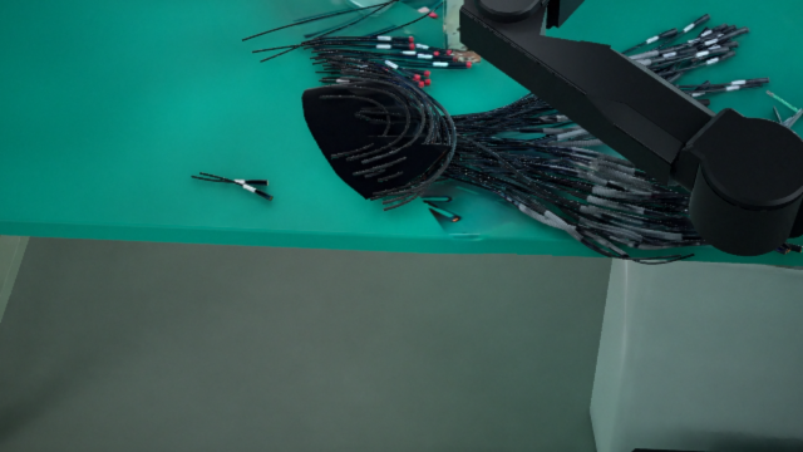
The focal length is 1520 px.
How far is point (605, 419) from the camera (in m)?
2.567
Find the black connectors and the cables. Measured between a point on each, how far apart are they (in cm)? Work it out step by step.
Black connectors: pixel (251, 181), depth ≈ 205.5 cm
Cables: pixel (557, 131), depth ≈ 210.3 cm
Difference across the image ≈ 42.5 cm
Depth difference = 210.3 - 205.5 = 4.8 cm
Total distance = √(difference across the image² + depth difference²) = √(42.5² + 4.8²) = 42.8 cm
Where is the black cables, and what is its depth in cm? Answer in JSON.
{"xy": [433, 54], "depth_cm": 225.3}
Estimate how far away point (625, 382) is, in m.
2.405
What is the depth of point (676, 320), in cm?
228.3
